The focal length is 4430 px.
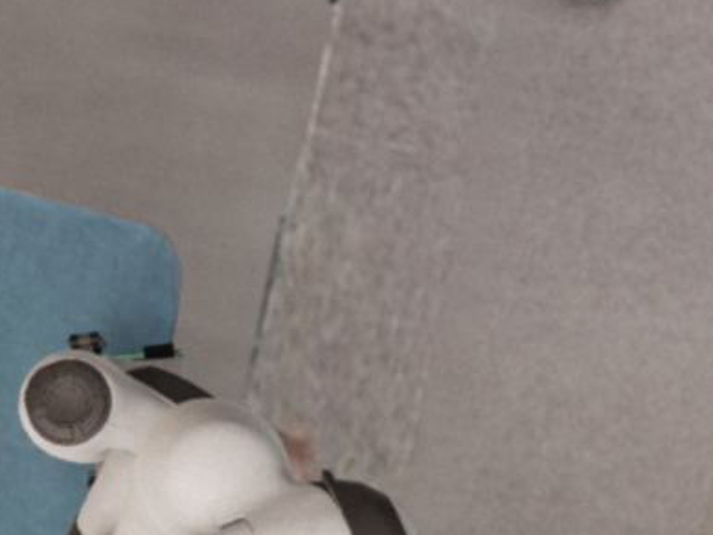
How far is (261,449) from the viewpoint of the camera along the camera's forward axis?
10.425ft

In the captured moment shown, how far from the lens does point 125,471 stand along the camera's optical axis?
3.490 meters

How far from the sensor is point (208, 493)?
316.4 centimetres

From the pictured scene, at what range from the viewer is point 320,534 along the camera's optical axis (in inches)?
122.79

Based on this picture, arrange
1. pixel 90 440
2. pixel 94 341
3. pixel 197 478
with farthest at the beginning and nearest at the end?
1. pixel 94 341
2. pixel 90 440
3. pixel 197 478

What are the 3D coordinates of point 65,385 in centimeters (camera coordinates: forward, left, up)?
(346.0, 22.7, -9.2)

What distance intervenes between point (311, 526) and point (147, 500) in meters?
0.166

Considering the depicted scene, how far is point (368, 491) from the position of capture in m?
3.149

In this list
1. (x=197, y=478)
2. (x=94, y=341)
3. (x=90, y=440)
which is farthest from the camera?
(x=94, y=341)

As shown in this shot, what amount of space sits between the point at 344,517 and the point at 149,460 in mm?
174

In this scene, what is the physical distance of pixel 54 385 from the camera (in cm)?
346.1

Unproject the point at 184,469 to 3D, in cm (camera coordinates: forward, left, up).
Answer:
(316.9, 12.3, -14.5)

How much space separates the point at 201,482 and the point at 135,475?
0.133m

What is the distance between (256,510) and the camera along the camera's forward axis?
315.6cm

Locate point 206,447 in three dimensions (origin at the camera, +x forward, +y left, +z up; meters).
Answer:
(3.169, 0.107, -0.129)

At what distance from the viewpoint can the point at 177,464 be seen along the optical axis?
3.173 metres

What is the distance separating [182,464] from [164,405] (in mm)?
319

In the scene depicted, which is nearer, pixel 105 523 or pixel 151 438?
pixel 151 438

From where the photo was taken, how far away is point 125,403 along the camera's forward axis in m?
3.465

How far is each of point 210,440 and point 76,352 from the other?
1.124ft

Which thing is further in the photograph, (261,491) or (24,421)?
(24,421)

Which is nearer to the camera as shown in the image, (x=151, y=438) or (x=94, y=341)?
(x=151, y=438)

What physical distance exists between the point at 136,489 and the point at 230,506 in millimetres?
141
